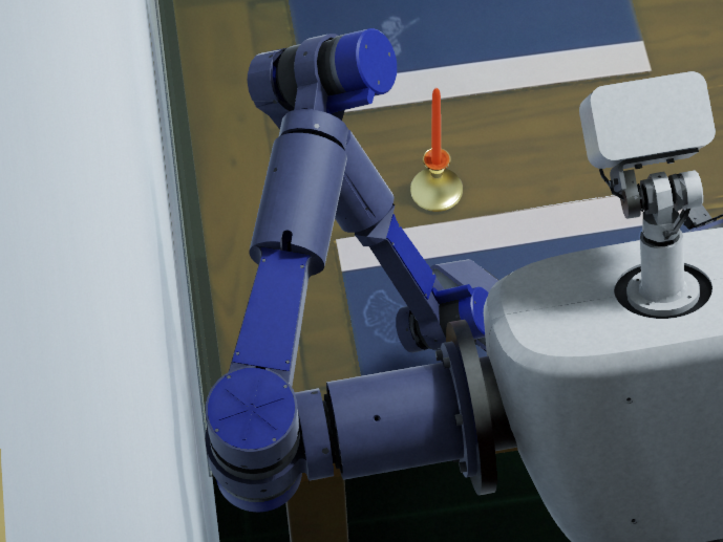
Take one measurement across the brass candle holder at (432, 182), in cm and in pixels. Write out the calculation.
Actual size ~ 6.1 cm
Edge pixels: (419, 172), (462, 191)
Size in pixels = sqrt((462 - 419)**2 + (191 - 172)**2) = 47 px
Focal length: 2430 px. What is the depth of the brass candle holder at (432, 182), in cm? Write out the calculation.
Depth = focal length * actual size / size in pixels = 2430 * 6.1 / 47 = 315.4 cm
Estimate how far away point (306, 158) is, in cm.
231.7
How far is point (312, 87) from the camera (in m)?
2.370
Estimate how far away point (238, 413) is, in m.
2.207
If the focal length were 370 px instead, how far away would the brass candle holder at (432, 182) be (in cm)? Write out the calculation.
Depth = focal length * actual size / size in pixels = 370 * 6.1 / 47 = 48.0 cm
